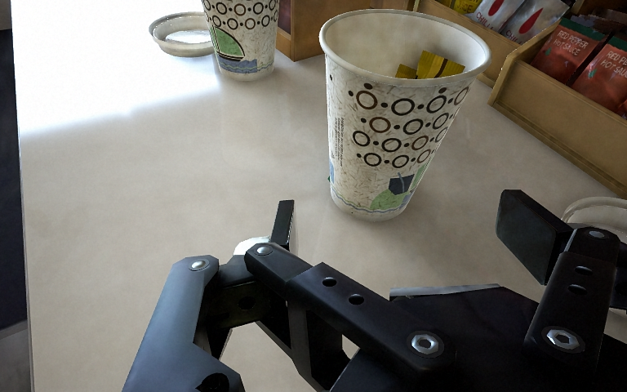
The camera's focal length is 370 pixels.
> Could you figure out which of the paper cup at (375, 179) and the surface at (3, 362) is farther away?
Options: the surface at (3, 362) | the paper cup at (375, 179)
the surface at (3, 362)
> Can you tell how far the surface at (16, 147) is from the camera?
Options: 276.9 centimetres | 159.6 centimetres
159.6 centimetres
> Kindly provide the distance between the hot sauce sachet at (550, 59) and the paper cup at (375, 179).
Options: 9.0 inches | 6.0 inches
9.0 inches
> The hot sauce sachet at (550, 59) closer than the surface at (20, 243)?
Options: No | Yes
Yes
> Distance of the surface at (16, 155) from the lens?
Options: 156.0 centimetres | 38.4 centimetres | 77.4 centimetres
156.0 centimetres
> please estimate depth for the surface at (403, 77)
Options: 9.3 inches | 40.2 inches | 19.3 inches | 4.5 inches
9.3 inches
